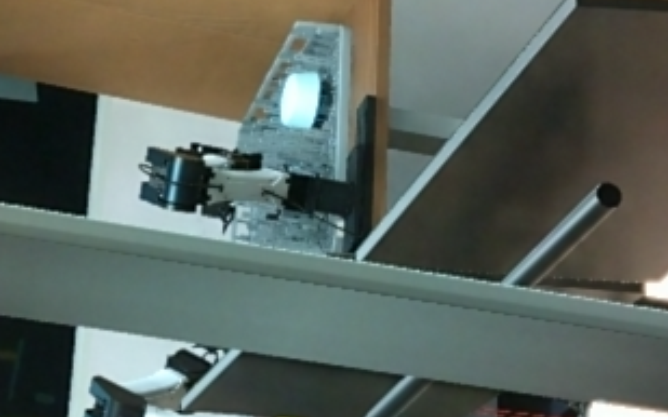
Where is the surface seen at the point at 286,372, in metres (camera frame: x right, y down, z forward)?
(-0.052, 0.179, 2.434)

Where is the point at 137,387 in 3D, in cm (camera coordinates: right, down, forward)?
(-33.4, 30.4, 377.8)

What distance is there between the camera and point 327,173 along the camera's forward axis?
4.20 metres

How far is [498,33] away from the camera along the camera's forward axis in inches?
202.34

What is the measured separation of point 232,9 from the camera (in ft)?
14.25

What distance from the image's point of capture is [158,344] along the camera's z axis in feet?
14.96

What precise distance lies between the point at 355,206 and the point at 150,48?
82.8 centimetres

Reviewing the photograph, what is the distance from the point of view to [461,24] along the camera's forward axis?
512.0cm

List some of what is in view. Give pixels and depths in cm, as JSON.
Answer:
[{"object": "light blue bowl", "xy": [305, 98], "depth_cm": 421.2}]

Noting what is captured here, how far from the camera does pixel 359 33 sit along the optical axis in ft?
13.78

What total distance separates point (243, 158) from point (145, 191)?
0.28 meters

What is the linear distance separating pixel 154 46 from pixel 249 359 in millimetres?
2212

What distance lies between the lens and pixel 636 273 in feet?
7.00

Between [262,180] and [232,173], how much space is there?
0.231 ft

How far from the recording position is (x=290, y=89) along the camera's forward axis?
4235 mm
